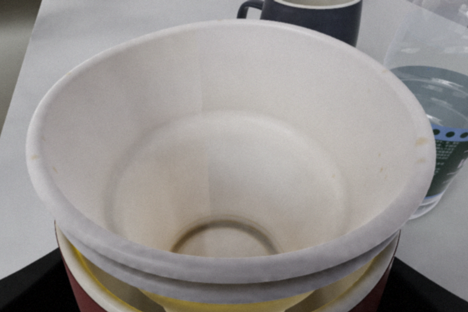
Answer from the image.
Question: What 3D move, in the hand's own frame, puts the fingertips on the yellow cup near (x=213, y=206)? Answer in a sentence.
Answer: The gripper should go 6 millimetres left, 13 millimetres up and 13 millimetres forward.

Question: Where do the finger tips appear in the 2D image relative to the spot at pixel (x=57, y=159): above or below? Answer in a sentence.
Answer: In the 2D image, the finger tips are below the spot at pixel (x=57, y=159).

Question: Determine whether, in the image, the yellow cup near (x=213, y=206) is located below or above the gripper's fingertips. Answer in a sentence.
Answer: The yellow cup near (x=213, y=206) appears above the gripper's fingertips in the image.

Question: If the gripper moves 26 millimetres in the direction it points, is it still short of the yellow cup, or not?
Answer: no

